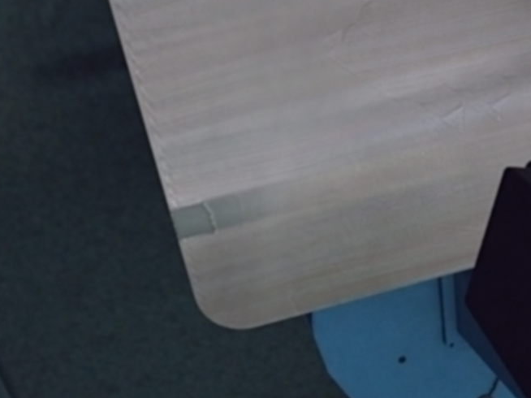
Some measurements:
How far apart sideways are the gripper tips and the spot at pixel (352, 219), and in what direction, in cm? right 7.7 cm
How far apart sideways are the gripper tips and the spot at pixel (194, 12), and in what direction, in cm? left 1.9 cm
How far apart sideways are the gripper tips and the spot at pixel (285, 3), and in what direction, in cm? right 2.9 cm
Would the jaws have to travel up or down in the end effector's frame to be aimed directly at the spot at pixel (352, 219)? down
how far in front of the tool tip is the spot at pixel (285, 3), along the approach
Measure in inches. 9.5 in
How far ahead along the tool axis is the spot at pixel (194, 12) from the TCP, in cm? 23.4 cm
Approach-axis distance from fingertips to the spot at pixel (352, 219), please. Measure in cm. 23.9 cm
